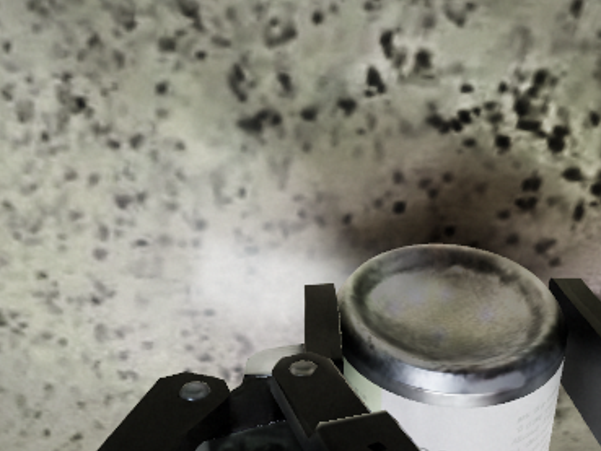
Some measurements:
Quick one: depth of the point at <126, 140> (centimeters)? No need to be exact.
18
What distance separates the point at <284, 148> from the camera (centimeters)? No need to be exact.
18
Need depth of the point at <140, 207> from the camera. In centimeters, please. No need to be exact.
19
What distance is the point at <41, 222> from the camera at (centimeters)? No need to be exact.
19
Guess how far the point at <28, 277> is from the lens. In centimeters, please. No need to be exact.
20
How far away from the viewer does the point at <422, 197> sit (centimeters)? No need to be exact.
19
